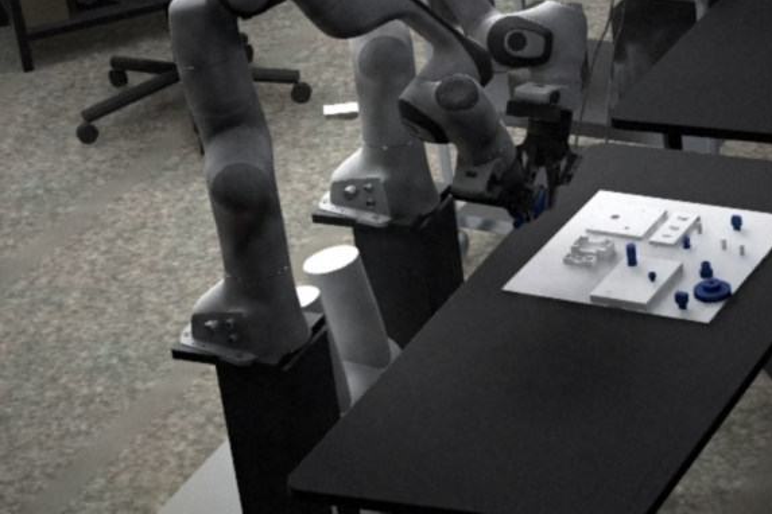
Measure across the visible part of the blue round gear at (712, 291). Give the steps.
Actual span ≈ 6.2 cm
Endpoints: (694, 291), (731, 291)
Apparent span = 731 - 694 = 37 px
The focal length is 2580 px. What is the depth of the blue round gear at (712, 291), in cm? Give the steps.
Distance = focal length * actual span / apparent span = 2580 * 6.2 / 37 = 432.3 cm
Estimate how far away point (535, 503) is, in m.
3.793
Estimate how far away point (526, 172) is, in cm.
438.1
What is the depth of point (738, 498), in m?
5.068
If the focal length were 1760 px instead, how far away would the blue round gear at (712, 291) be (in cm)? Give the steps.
Distance = focal length * actual span / apparent span = 1760 * 6.2 / 37 = 294.9 cm
